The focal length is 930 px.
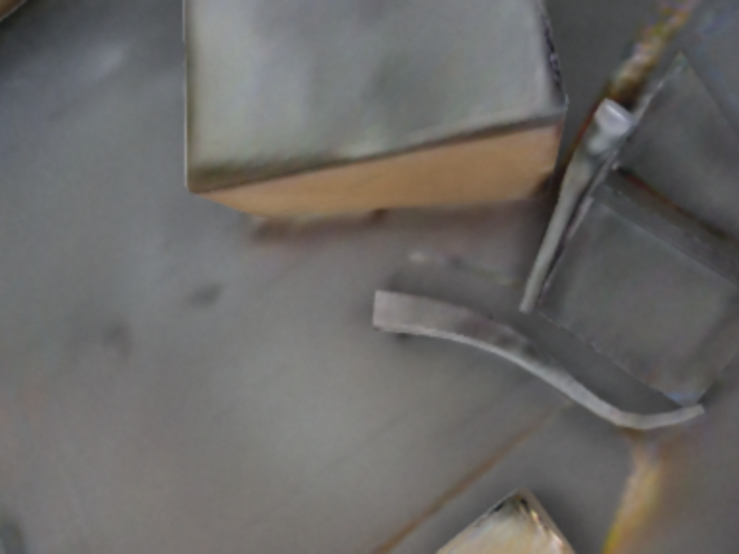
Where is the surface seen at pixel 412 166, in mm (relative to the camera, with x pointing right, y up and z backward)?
(9, 23, -196)

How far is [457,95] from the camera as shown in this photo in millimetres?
185

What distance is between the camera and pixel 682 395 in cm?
22.1

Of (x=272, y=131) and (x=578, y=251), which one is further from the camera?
(x=578, y=251)

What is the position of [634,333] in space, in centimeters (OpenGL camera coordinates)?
(6.3, -1.4, -22.5)

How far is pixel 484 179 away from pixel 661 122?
54 millimetres

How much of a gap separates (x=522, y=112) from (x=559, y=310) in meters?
0.061

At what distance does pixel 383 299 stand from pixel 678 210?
0.245ft

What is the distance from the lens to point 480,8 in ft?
0.615

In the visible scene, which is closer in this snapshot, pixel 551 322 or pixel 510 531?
pixel 510 531

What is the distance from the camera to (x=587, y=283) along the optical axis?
0.746 ft

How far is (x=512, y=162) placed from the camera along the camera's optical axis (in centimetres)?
20.5

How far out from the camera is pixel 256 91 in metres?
0.188

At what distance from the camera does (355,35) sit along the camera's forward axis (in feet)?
0.618

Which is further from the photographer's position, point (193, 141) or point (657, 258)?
point (657, 258)

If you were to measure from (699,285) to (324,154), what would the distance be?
0.100m

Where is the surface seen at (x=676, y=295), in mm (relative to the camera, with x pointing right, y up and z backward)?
(73, -4, -226)

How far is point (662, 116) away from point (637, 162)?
0.044 ft

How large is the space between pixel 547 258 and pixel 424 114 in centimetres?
5.8

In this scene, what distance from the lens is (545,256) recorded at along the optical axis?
0.737ft

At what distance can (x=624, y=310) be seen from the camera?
8.89 inches
